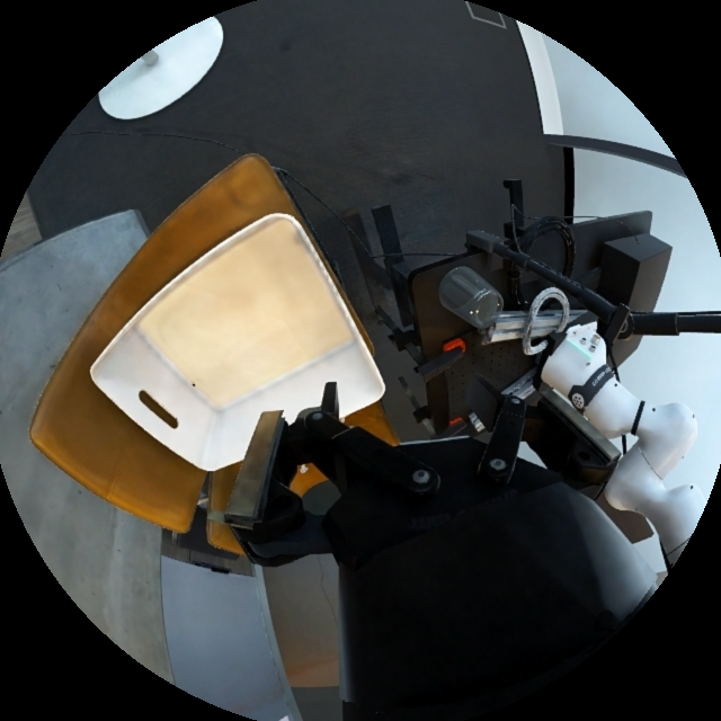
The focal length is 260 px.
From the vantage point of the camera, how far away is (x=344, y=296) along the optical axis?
0.48m

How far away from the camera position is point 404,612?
0.03 m

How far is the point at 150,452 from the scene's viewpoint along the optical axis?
0.35m

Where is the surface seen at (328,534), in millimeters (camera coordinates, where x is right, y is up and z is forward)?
(-9, -50, 62)

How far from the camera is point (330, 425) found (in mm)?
104

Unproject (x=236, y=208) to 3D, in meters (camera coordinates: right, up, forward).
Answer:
(-0.183, 0.223, 0.305)

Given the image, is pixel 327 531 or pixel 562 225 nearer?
pixel 327 531

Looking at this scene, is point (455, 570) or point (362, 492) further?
point (362, 492)

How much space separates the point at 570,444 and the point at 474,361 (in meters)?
0.44

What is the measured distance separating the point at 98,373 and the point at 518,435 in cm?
48.7

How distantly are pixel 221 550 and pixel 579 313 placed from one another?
6.104 ft

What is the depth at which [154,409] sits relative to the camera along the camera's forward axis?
404mm

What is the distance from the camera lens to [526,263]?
0.29m

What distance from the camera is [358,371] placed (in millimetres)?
439

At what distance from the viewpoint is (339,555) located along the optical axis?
5.5cm

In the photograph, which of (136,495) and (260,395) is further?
(260,395)

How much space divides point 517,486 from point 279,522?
0.240 ft

